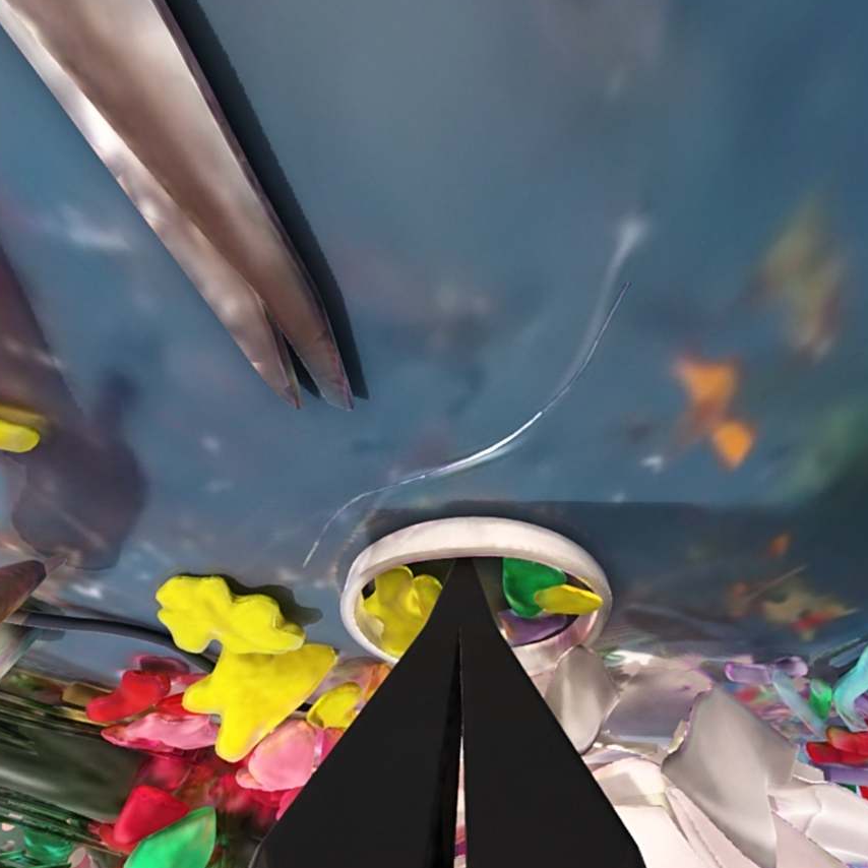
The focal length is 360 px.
If the gripper moves 0.038 m in the direction it points, is it still short of point (197, 762), or not? no
What is the full left/right, up/down, forward/back move of the jaws toward the yellow flower at (273, 687) in m? 0.078 to the left, 0.070 down and 0.005 forward
What's the camera depth reading for point (160, 700) in m? Digits only. 0.164
